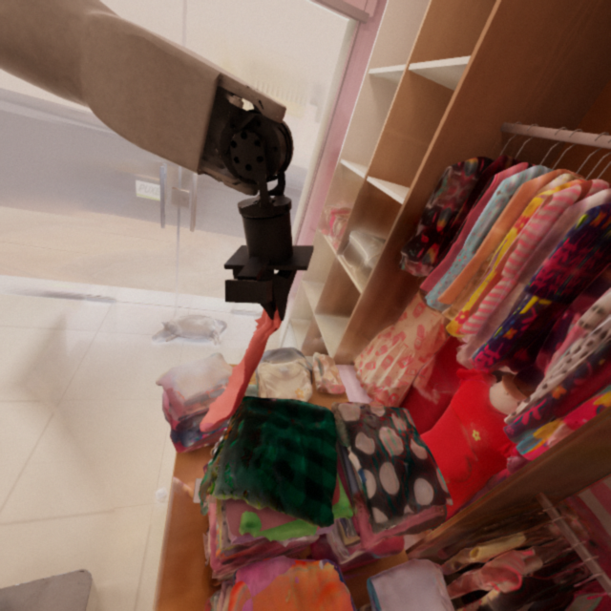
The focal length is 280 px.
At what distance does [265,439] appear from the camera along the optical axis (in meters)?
0.47

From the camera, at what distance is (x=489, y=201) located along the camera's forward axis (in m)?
0.82

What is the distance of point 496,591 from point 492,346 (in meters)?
0.56

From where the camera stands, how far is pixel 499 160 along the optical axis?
0.89 m

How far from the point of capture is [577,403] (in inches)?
22.96

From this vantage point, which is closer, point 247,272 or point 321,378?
point 247,272

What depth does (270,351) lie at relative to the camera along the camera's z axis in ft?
3.61

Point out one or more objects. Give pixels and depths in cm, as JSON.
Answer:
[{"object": "black polka dot shirt", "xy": [400, 449], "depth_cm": 56.4}, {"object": "green plaid shirt", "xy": [297, 433], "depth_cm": 50.7}, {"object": "coral red shirt", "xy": [251, 362], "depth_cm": 37.9}, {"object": "lime green shirt", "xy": [250, 521], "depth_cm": 40.7}]

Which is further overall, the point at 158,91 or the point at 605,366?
the point at 605,366

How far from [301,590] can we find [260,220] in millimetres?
537

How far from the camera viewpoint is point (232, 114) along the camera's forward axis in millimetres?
257

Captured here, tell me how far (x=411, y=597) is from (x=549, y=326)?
2.238ft

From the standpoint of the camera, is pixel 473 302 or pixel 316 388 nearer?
pixel 473 302

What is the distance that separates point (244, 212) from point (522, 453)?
770 millimetres

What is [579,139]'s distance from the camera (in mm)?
730

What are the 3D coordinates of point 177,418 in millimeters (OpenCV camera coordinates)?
(-321, 283, 707)

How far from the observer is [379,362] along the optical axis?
128.6 cm

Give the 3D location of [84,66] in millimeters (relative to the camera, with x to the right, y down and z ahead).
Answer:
(-197, -213, 252)
